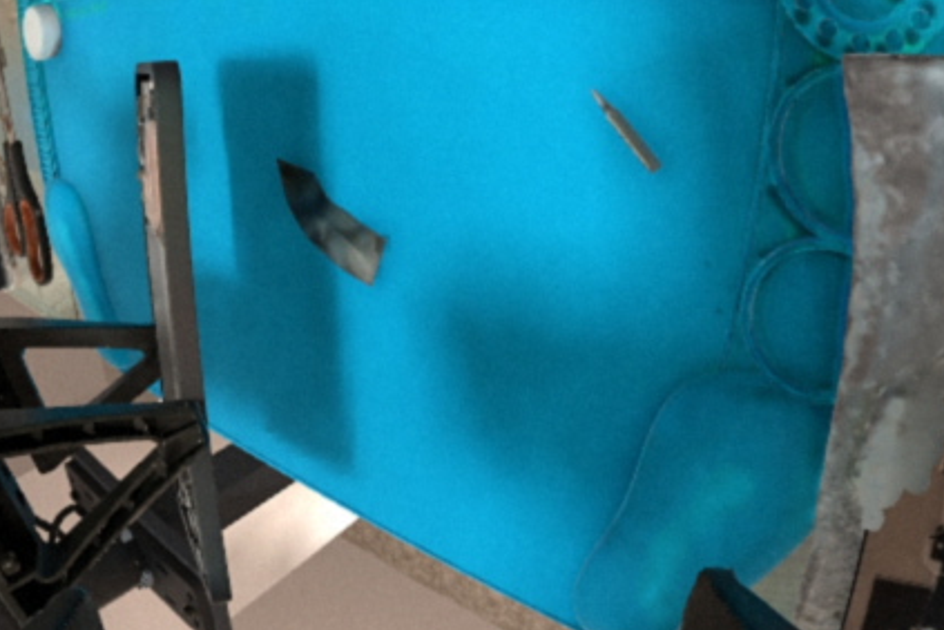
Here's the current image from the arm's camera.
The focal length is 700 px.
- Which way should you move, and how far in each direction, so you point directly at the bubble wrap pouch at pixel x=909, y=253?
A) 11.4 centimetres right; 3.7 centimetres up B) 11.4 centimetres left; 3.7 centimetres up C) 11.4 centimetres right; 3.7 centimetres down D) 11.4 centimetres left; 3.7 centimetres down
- A
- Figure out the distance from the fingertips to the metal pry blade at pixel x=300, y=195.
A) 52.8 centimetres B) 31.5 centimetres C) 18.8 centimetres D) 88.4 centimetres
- C
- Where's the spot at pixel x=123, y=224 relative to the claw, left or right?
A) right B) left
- B
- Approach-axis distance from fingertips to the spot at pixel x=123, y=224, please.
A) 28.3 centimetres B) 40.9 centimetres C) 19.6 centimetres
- A
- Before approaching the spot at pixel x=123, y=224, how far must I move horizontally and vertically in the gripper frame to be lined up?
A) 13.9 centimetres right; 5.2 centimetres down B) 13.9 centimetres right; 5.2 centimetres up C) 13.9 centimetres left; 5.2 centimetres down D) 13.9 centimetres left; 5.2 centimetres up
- C
